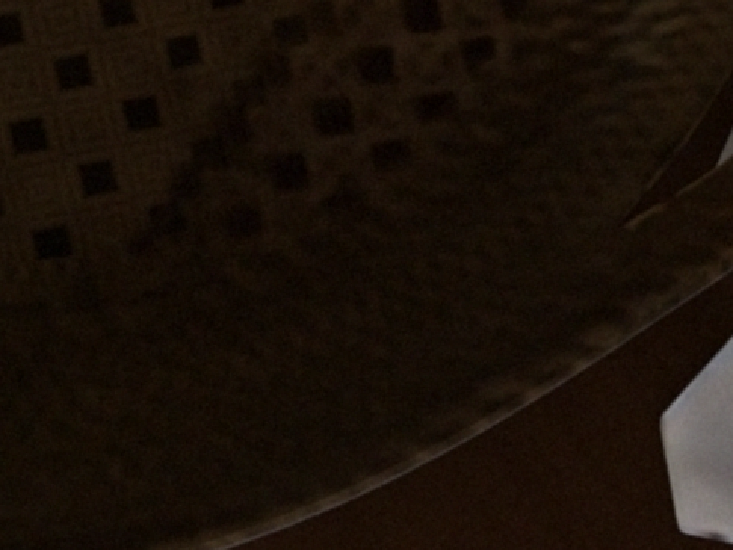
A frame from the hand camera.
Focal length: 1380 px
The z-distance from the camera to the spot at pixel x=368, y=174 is 13.6 in.
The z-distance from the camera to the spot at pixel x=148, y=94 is 13.5 in.
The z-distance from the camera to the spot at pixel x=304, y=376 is 12.0 in.
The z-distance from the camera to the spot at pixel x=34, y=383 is 12.1 in.
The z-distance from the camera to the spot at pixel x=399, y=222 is 13.2 in.
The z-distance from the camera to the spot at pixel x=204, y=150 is 13.5 in.
